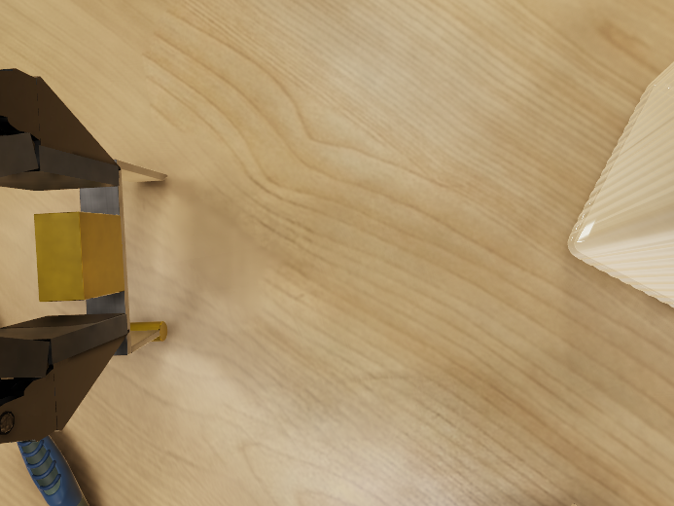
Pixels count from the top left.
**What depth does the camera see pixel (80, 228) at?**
14.5 centimetres

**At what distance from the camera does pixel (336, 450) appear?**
19.5 centimetres

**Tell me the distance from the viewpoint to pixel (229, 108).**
21.3 centimetres

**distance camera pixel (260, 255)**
20.5 centimetres

